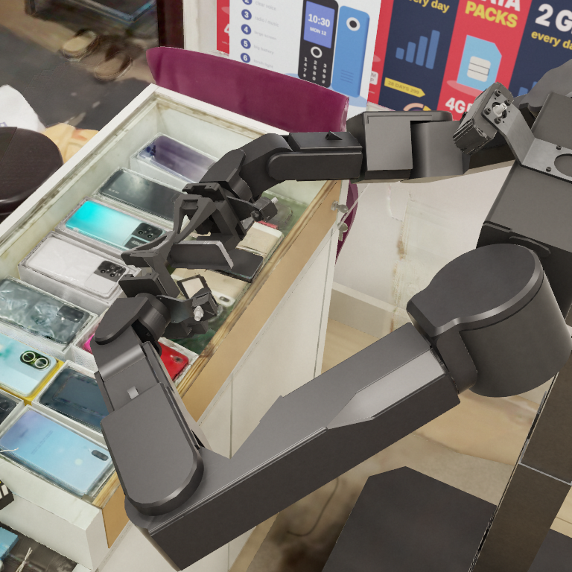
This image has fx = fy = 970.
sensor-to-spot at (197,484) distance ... 3 feet
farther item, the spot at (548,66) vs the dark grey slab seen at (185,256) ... The spot at (548,66)
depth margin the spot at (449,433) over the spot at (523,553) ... 3 feet
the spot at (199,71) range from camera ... 6 feet
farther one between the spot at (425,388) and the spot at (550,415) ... The spot at (550,415)
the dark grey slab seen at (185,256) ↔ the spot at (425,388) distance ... 2 feet
